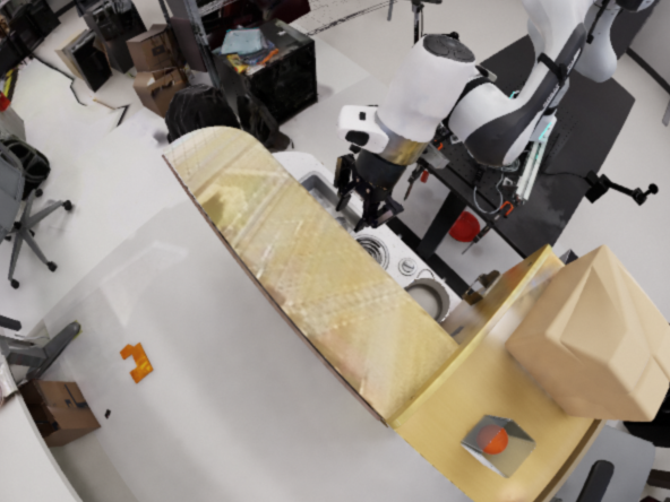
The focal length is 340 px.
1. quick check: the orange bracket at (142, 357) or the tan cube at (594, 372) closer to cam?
the tan cube
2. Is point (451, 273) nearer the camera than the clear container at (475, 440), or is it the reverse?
the clear container at (475, 440)
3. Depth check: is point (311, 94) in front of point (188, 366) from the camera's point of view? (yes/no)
no
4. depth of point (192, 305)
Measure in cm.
149 cm
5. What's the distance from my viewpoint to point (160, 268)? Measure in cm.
155 cm
